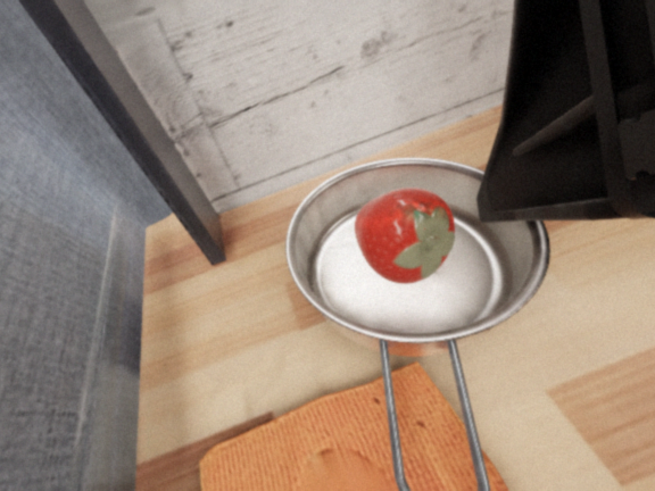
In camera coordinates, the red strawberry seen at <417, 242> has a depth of 4 inches.
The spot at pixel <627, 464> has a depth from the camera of 4 inches.
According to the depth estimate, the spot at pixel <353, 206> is 7 inches from the camera.
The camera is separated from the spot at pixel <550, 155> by 4 inches.
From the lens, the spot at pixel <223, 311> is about 6 inches away.
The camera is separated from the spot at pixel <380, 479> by 4 inches.
